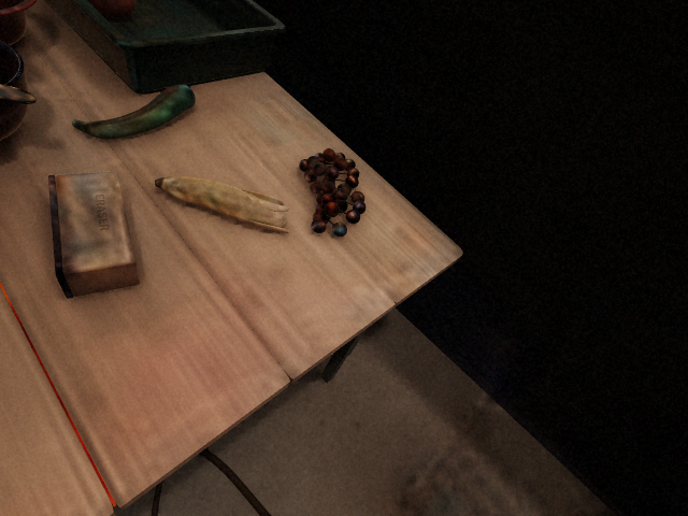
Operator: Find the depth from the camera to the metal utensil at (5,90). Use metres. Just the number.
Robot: 0.371
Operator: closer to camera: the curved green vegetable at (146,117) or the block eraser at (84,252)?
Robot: block eraser
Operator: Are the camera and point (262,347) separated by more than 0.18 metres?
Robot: yes
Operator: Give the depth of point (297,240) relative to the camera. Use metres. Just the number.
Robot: 0.457
